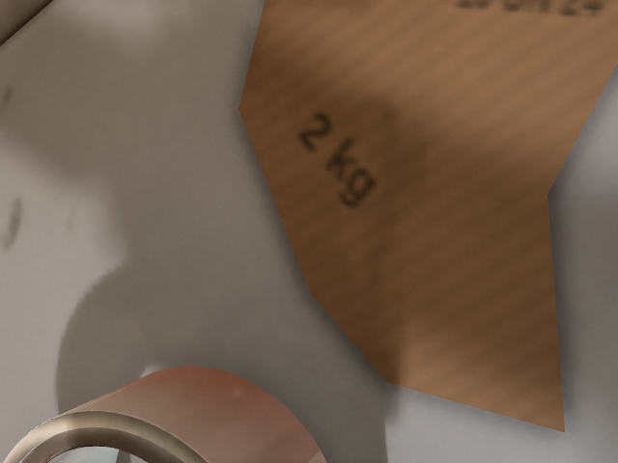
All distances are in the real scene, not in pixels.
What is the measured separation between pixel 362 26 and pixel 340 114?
33mm

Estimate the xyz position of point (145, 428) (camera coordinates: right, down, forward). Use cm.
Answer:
(-4.2, 5.0, 15.0)

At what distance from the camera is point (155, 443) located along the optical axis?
0.15 m

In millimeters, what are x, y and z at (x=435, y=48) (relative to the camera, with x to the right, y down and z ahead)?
(45, -65, 209)

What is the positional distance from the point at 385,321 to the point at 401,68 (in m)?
0.09

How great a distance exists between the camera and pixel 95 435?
0.16 metres

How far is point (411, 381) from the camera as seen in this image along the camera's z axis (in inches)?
8.13

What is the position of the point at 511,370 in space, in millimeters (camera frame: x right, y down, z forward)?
(68, 47, 197)

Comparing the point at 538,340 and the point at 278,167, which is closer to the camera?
the point at 538,340

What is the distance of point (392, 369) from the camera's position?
209mm

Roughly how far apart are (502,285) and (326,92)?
94 millimetres

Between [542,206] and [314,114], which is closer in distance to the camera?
[542,206]

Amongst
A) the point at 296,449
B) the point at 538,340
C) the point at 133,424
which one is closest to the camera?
the point at 133,424

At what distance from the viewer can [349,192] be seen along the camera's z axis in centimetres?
21.6

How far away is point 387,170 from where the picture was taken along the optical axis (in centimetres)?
21.2

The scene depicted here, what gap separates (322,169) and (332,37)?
50mm

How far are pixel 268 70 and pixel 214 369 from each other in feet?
0.37

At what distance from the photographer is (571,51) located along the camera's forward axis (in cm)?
19.6

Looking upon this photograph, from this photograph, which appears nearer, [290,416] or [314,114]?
[290,416]

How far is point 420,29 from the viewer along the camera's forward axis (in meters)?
0.21

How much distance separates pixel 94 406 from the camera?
16.0 cm

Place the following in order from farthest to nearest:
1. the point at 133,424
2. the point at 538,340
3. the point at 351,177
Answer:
the point at 351,177 → the point at 538,340 → the point at 133,424

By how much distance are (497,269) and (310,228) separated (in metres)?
0.07
